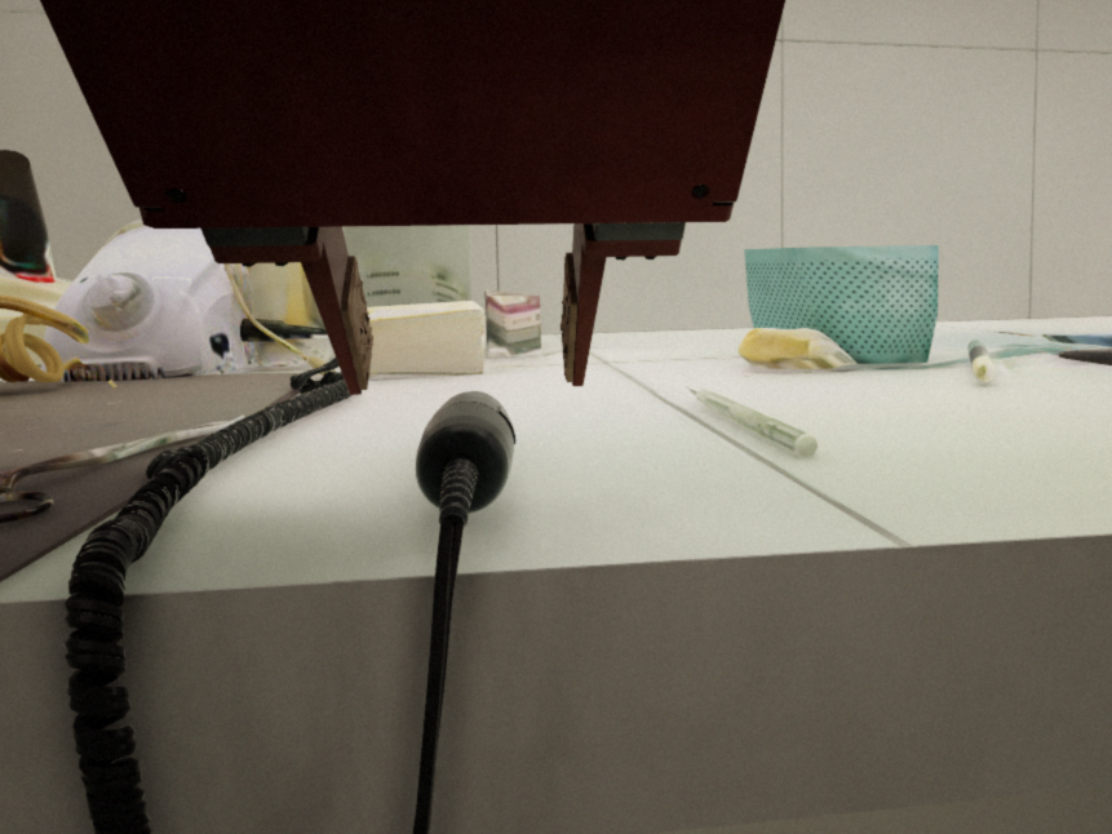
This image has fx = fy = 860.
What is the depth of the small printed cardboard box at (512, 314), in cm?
65.8
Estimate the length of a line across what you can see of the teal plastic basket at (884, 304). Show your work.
Physical size ≈ 14.1 cm
Edge pixels: (749, 304), (937, 304)
Apparent size = 937 - 749 = 188 px
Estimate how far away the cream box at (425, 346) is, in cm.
57.3
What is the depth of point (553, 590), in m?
0.206
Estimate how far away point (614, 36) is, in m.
0.176
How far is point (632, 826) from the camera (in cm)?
21.4
